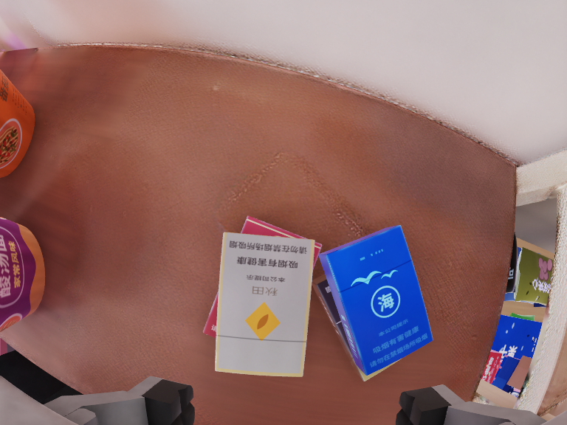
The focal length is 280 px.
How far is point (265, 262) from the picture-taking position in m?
0.161

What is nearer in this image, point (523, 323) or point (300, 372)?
point (300, 372)

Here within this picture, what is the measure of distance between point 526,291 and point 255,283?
0.554 meters

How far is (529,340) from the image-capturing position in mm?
348

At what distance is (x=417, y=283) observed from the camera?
16.6 cm

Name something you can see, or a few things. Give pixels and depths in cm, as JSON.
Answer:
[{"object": "blue cigarette pack", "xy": [379, 302], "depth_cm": 16.3}, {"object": "grey cigarette pack", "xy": [270, 324], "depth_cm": 15.6}]

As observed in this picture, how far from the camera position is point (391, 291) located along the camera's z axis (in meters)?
0.164

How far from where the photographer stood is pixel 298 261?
6.39 inches

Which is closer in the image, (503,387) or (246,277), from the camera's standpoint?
(246,277)

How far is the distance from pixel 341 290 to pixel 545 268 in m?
0.578

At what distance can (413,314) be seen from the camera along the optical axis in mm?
163

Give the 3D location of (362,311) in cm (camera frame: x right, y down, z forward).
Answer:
(5.0, 6.2, 16.1)

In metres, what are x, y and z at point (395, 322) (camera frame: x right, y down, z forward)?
(0.073, 0.072, 0.162)

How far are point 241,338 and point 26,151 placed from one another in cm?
28.9

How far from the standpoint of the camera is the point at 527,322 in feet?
1.167

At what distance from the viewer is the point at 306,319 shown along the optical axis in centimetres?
15.8

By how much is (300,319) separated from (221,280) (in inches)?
2.07

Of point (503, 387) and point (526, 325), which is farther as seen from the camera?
point (526, 325)
